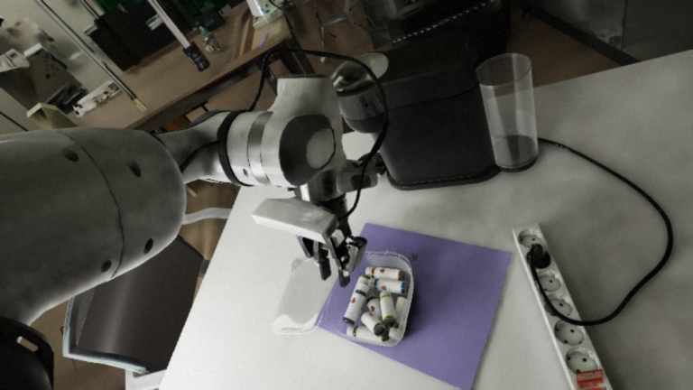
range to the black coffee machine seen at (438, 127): 75 centimetres
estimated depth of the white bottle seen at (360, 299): 72 centimetres
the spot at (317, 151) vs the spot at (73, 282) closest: The spot at (73, 282)
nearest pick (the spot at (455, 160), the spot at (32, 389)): The spot at (32, 389)
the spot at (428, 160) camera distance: 82 centimetres
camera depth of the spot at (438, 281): 72 centimetres
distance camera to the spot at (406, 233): 82 centimetres
